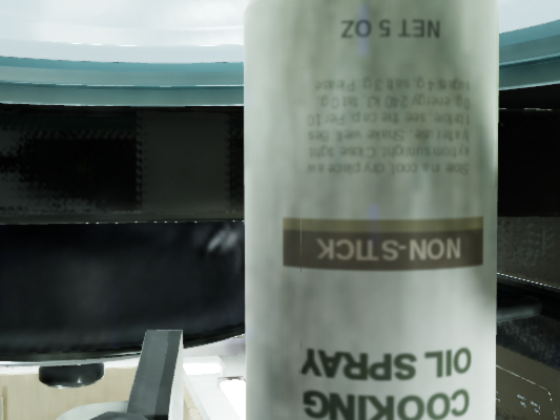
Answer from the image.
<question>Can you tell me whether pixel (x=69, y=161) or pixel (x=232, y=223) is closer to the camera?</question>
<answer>Pixel (x=69, y=161).</answer>
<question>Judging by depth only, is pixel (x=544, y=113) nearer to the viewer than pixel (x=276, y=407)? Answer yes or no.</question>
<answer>No.</answer>
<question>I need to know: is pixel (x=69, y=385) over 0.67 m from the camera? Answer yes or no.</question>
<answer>No.</answer>
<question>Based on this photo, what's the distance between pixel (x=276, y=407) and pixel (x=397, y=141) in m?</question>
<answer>0.056 m.</answer>
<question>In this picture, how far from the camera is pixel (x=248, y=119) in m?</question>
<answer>0.156 m.</answer>
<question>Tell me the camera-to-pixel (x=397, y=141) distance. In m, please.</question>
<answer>0.138 m.</answer>
